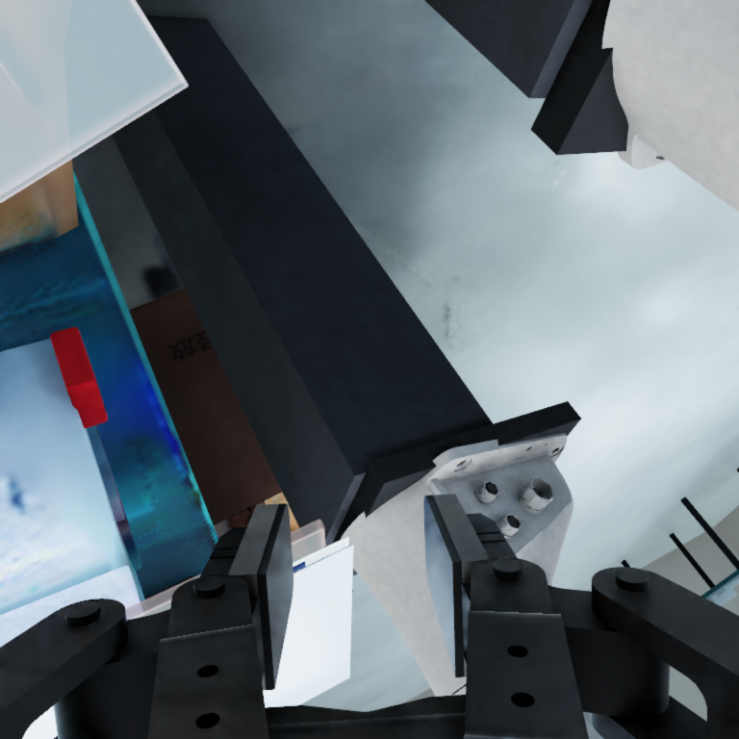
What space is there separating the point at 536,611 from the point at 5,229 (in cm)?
20.2

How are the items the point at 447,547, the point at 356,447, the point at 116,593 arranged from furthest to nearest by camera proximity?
the point at 356,447 > the point at 116,593 > the point at 447,547

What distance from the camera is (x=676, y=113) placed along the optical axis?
0.267m

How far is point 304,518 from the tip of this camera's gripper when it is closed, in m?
0.472

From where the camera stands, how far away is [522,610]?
0.101 m

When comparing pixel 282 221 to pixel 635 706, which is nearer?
pixel 635 706

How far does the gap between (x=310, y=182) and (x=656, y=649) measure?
701 mm

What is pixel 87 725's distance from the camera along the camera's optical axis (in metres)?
0.101

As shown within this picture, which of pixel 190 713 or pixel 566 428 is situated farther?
pixel 566 428

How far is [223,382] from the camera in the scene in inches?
46.19

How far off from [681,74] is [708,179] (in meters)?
0.052

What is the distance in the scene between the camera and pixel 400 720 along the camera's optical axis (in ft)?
0.262

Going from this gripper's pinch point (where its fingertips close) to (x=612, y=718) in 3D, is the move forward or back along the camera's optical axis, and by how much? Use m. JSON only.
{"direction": "back", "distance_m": 0.045}

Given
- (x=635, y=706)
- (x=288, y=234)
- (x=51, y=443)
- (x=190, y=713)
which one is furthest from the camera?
(x=288, y=234)

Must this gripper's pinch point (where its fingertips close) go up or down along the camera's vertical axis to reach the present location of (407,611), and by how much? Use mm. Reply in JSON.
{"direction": "down", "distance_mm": 140}

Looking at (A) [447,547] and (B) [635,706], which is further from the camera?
(A) [447,547]

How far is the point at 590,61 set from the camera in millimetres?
276

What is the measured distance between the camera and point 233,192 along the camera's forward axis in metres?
0.696

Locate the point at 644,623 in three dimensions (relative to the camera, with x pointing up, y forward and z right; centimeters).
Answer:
(-3.6, 9.7, 3.9)

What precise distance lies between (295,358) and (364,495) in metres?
0.128

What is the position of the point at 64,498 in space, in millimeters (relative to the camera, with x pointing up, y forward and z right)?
(-42, 222, -98)

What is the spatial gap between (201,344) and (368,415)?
738 millimetres

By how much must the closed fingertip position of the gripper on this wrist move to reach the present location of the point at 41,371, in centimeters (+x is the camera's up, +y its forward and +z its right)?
(3.9, 9.9, -11.7)

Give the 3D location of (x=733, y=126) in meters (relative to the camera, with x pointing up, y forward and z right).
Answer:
(0.087, 0.247, 0.131)

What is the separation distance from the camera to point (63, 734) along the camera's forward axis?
0.102 m

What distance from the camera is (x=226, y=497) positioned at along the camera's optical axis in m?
1.055

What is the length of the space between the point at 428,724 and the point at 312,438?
0.486 metres
